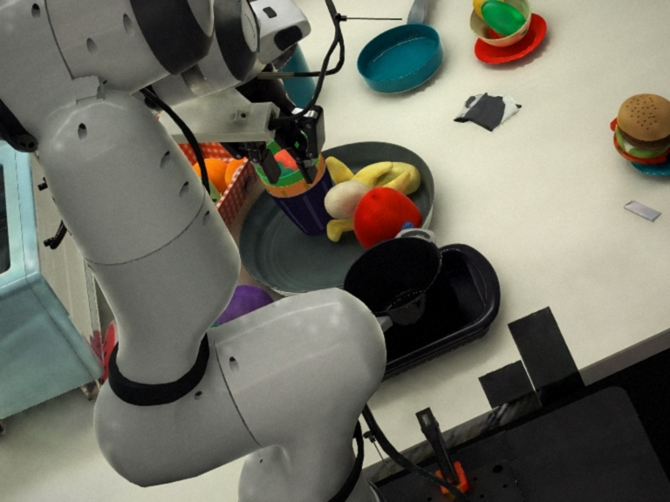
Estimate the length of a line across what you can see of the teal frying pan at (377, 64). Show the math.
True size ≈ 11.9 cm
Edges: (369, 87), (433, 28)
Size in the image = √((433 - 369)² + (87 - 28)²) = 87 px
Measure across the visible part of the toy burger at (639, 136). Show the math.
True size ≈ 8.0 cm
Edges: (639, 94), (639, 164)
Size in the image = 164 - 94 = 70 px
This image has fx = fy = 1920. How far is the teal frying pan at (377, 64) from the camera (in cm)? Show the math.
Depth = focal length × true size / size in the image = 1920 × 11.9 / 87 = 262.6 cm
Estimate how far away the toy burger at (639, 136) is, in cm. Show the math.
Depth = focal length × true size / size in the image = 1920 × 8.0 / 70 = 219.4 cm
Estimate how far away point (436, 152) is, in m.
2.36
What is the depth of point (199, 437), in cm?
157.2
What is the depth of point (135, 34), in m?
1.45
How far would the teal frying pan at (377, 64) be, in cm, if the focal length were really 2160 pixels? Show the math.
Depth = focal length × true size / size in the image = 2160 × 11.9 / 87 = 295.4 cm
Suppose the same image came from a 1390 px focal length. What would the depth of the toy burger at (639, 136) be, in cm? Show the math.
Depth = focal length × true size / size in the image = 1390 × 8.0 / 70 = 158.9 cm
